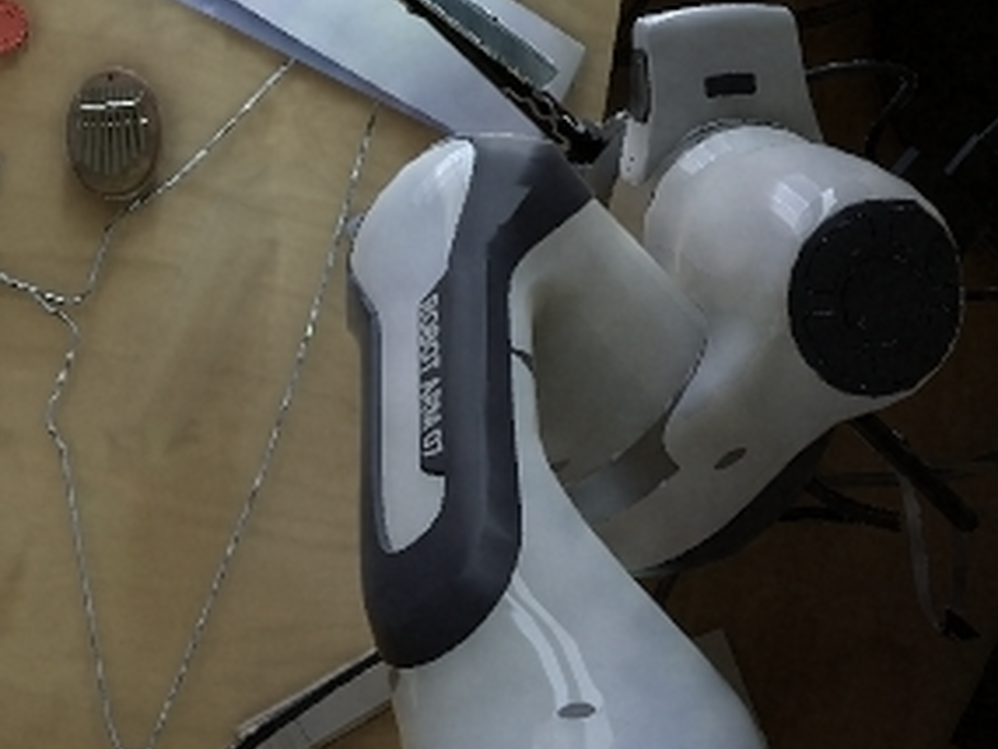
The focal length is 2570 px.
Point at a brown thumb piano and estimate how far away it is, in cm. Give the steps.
Location: (120, 169)
Endpoints: (115, 66), (115, 198)
Size in the image = 198 - 66 = 132 px
Real size ≈ 7.3 cm
Depth = focal length * real size / size in the image = 2570 * 7.3 / 132 = 142.1 cm
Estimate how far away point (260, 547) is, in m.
1.397
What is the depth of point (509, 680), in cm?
74.7
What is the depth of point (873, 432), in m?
1.466
